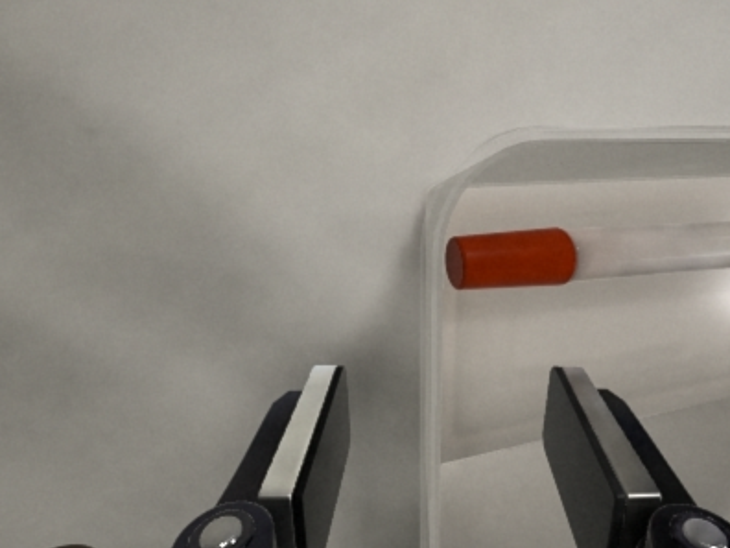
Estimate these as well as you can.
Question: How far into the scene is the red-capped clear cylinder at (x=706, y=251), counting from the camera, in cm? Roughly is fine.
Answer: 11 centimetres.

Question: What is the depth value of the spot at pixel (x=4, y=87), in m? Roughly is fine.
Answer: 0.09 metres.

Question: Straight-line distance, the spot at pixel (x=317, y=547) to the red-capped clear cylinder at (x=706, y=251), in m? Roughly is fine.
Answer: 0.12 metres.

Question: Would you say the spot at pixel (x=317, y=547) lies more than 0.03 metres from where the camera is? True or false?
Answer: True.

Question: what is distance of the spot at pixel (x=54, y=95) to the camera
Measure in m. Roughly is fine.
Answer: 0.10 metres.

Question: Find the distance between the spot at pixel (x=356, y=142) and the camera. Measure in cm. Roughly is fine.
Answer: 11 centimetres.

